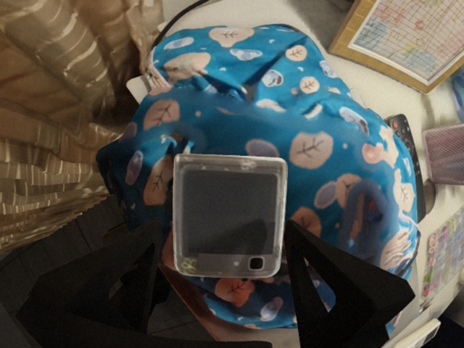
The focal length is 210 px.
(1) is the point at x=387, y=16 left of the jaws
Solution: No
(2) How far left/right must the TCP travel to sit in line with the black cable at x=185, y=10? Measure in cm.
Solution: Approximately 4.3 centimetres left.
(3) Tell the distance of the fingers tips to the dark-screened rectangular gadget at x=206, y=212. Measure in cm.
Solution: I'd put it at 2.2 centimetres.
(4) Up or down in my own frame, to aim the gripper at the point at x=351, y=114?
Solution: To aim directly at the point at x=351, y=114, the end effector must shift, in its own frame, up.
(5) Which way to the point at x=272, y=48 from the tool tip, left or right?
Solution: Right.
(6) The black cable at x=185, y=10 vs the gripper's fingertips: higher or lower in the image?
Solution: In the image, the black cable at x=185, y=10 appears higher than the gripper's fingertips.
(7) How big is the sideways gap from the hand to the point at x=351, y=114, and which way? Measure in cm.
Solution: 11.1 centimetres right to line up with the point at x=351, y=114.
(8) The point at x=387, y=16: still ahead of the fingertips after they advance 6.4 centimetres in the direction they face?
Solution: Yes
